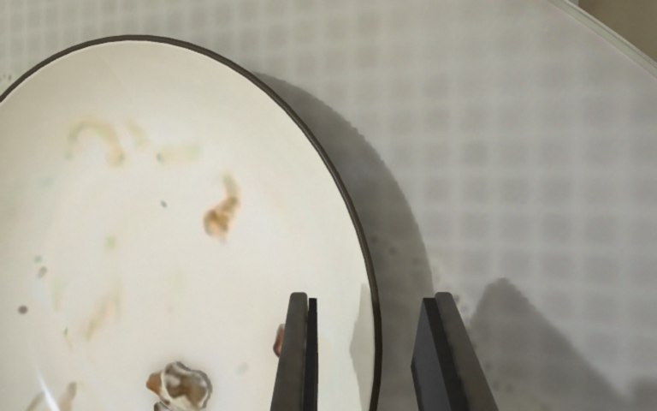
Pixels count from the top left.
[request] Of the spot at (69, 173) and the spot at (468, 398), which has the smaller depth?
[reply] spot at (468, 398)
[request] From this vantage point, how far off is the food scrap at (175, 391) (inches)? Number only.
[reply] 6.7
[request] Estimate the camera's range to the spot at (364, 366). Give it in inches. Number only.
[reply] 5.2
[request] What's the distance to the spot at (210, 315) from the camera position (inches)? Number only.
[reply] 6.7
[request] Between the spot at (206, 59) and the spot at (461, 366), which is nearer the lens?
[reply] spot at (461, 366)
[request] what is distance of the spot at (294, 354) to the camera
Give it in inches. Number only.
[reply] 3.5
